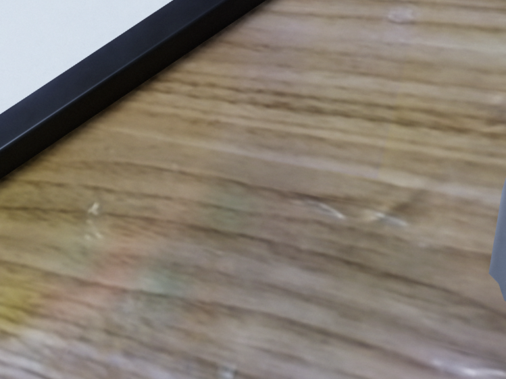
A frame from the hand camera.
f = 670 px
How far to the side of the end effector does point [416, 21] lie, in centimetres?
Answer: Right 7.8 centimetres
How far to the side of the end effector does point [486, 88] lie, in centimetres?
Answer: Right 9.0 centimetres
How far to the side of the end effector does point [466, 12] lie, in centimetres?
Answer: Right 9.2 centimetres
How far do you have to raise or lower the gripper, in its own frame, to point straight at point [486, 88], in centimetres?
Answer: Down 2.1 centimetres
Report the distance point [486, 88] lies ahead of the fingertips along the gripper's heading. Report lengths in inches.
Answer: Roughly 4.3 inches
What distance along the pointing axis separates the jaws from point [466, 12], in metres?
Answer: Roughly 0.132 metres
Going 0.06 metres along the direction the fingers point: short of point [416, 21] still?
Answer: Yes
